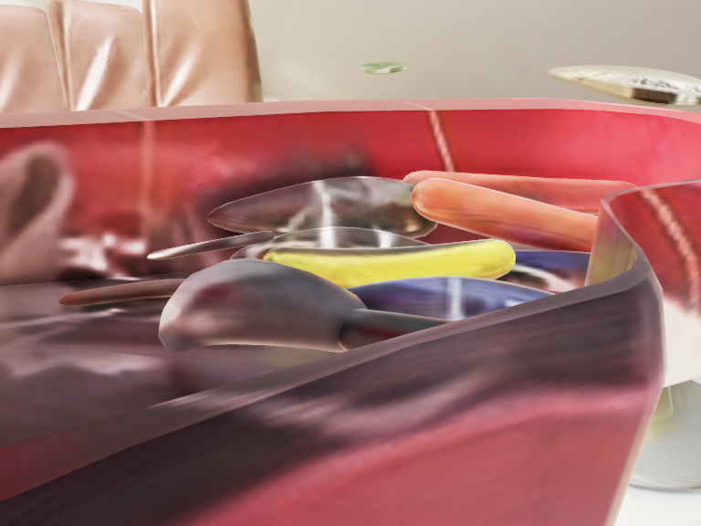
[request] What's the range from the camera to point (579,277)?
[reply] 24.3 centimeters.
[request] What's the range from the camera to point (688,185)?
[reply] 19.8 centimeters.
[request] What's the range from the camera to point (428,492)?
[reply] 12.1 centimeters.
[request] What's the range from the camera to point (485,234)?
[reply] 25.7 centimeters.
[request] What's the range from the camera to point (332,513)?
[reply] 10.6 centimeters.
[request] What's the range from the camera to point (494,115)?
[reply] 29.8 centimeters.
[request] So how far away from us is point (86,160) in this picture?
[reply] 25.8 centimeters.
